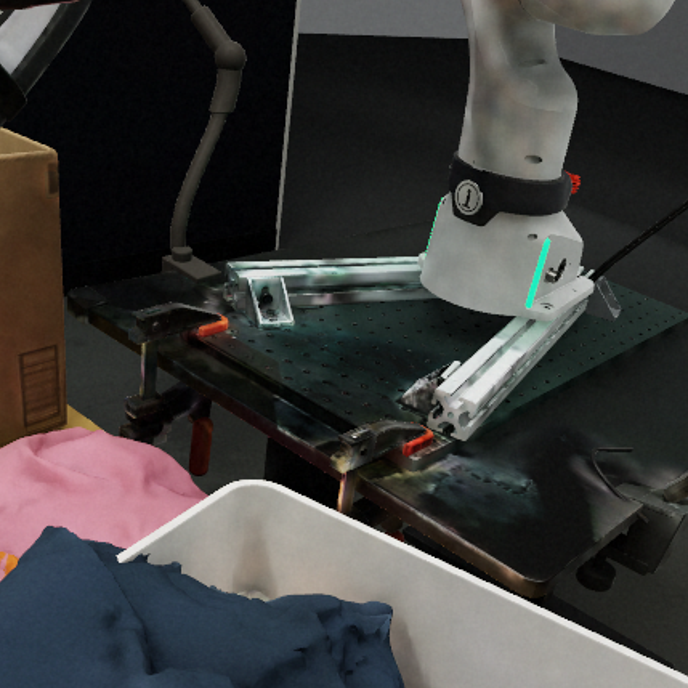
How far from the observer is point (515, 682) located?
19.89 inches

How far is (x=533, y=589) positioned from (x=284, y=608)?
0.24 meters

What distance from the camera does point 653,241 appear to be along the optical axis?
4.991ft

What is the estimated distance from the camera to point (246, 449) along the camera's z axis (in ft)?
7.50

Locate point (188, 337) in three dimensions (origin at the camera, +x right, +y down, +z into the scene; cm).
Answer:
(-15.1, -0.1, 91.2)

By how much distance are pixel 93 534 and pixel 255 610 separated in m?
0.33

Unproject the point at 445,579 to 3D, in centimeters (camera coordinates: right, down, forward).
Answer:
(6.1, 14.1, 51.3)

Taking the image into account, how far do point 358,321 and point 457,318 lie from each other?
0.13 m

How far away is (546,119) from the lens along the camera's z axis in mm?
889

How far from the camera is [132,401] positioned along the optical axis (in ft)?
2.89

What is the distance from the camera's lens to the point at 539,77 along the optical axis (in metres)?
0.89

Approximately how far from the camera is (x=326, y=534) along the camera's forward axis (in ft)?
1.81

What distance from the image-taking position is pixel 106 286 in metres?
1.01

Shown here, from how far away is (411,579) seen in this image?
0.53 metres

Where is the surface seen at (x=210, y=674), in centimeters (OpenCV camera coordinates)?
(-5.8, 14.5, 37.9)
